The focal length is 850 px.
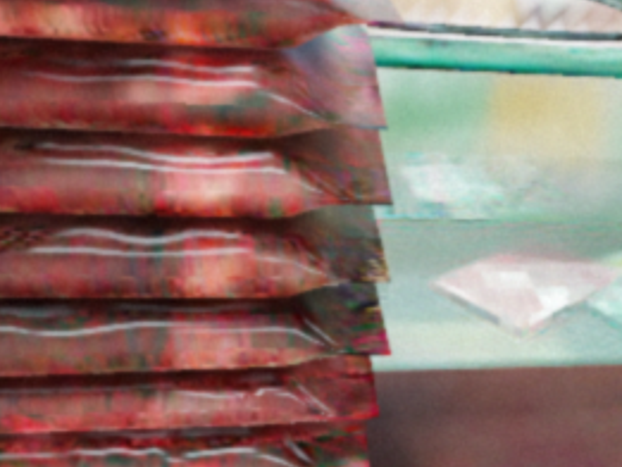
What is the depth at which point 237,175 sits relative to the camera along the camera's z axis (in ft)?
0.47

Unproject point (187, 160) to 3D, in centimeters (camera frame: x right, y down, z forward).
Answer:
(-2.0, -1.2, 14.5)

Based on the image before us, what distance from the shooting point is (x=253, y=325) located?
0.508 ft

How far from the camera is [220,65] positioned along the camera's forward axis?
0.14 metres

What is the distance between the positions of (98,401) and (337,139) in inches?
2.52

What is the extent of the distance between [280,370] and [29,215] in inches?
2.03

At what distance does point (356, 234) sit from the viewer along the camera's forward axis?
166mm

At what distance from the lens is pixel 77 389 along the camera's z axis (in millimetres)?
162

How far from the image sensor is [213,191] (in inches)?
5.68

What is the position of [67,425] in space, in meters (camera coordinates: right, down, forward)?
(-0.043, 0.034, 0.164)

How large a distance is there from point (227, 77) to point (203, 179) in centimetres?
1.7

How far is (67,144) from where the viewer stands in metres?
0.15

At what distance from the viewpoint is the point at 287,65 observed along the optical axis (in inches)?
5.64

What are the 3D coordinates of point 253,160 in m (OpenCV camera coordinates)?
(-0.009, -0.012, 0.145)

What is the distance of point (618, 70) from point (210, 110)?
0.13m

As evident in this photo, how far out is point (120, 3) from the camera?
133 mm
